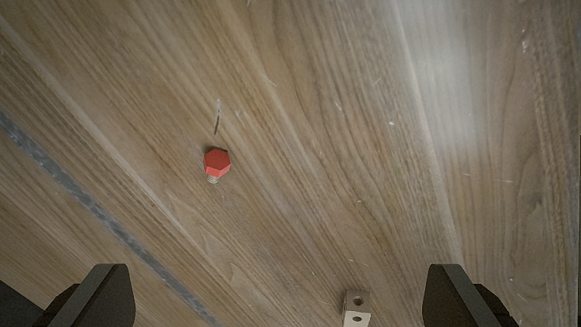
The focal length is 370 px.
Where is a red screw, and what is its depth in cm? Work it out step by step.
Pixel: (214, 160)
Edges: (213, 149), (219, 176)
Span in pixels = sqrt((219 - 213)^2 + (176 - 149)^2) = 28 px
Physical span ≈ 2.7 cm
Depth = focal length * physical span / span in pixels = 370 * 2.7 / 28 = 35.7 cm
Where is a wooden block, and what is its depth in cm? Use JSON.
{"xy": [355, 315], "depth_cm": 43.7}
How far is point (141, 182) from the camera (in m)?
0.38
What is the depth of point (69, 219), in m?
0.44
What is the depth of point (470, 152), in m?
0.31
